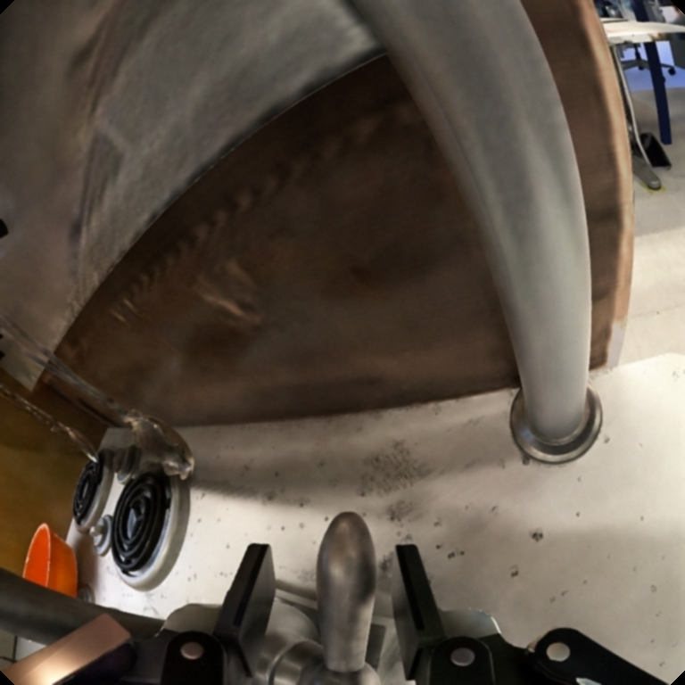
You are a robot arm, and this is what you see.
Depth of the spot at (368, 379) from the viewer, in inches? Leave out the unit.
6.2

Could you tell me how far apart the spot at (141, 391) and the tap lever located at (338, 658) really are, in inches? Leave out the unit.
10.0

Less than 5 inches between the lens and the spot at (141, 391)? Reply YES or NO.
NO

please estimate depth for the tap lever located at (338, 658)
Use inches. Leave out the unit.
2.6

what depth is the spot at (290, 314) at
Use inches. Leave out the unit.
5.1

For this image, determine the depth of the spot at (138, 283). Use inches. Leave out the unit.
5.1

